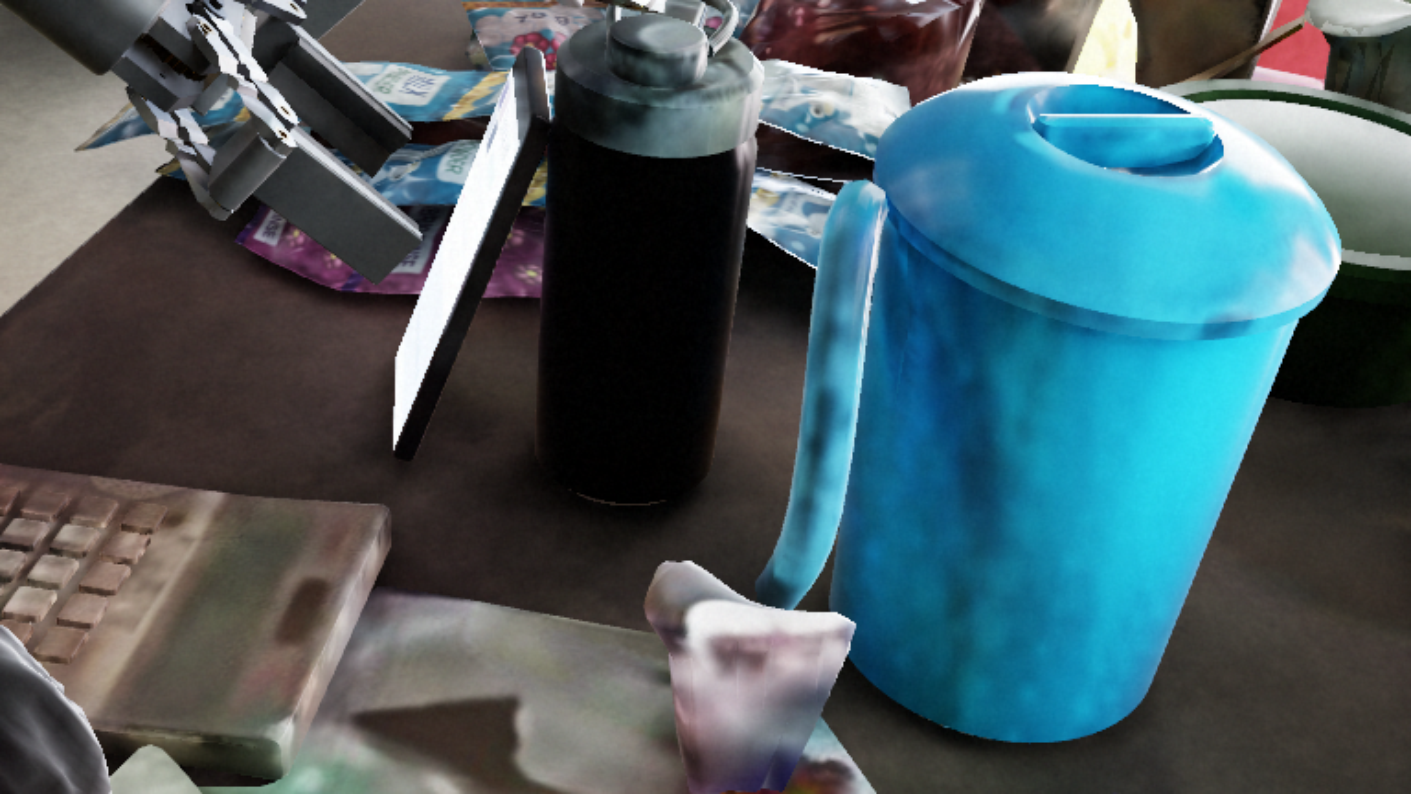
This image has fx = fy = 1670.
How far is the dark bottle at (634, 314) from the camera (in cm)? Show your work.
Physical size ≈ 7.1 cm
Opposite edges: (540, 305), (732, 324)
Apparent size = √((732 − 540)² + (324 − 305)²) = 193 px
Distance = focal length × physical size / apparent size = 1670 × 7.1 / 193 = 61.4 cm
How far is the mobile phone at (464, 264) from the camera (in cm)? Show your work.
Physical size ≈ 15.9 cm
Opposite edges: (391, 447), (545, 66)
Apparent size = √((545 − 391)² + (447 − 66)²) = 411 px
Distance = focal length × physical size / apparent size = 1670 × 15.9 / 411 = 64.6 cm
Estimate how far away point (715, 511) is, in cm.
64.6
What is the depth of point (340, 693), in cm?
54.4
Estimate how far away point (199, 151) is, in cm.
52.4
